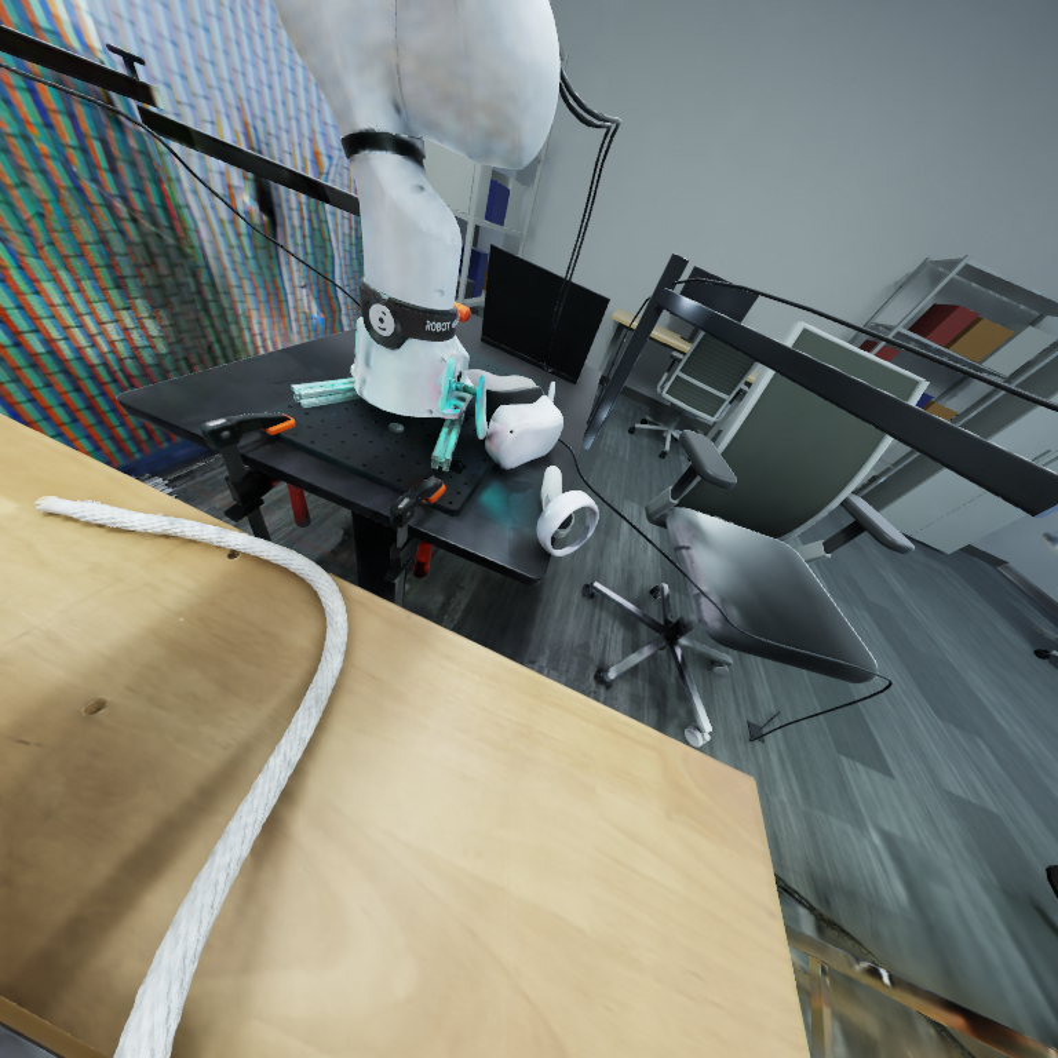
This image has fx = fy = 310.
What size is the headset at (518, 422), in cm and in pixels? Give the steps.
Physical size ≈ 15.7 cm
Endpoints: (509, 376), (527, 461)
Size in pixels = √((527 - 509)² + (461 - 376)²) = 87 px
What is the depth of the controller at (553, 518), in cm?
40.8
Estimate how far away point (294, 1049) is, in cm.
15.1
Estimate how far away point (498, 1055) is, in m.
0.166
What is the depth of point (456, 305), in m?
0.464
